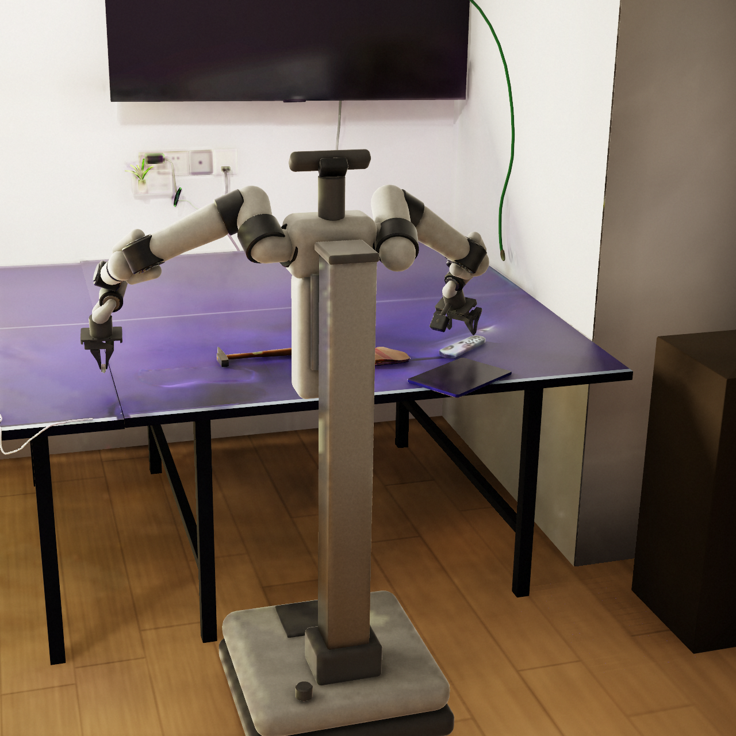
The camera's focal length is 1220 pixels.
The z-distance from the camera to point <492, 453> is 4.46 meters.
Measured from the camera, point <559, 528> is 3.91 meters away.
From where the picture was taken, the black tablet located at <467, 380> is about 3.20 meters away.
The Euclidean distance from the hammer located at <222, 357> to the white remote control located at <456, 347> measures 0.66 meters.
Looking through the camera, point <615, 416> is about 3.68 meters away.
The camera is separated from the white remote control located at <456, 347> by 3.44 meters.
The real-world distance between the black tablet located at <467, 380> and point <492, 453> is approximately 1.30 meters.
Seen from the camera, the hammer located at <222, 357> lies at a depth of 3.31 meters.
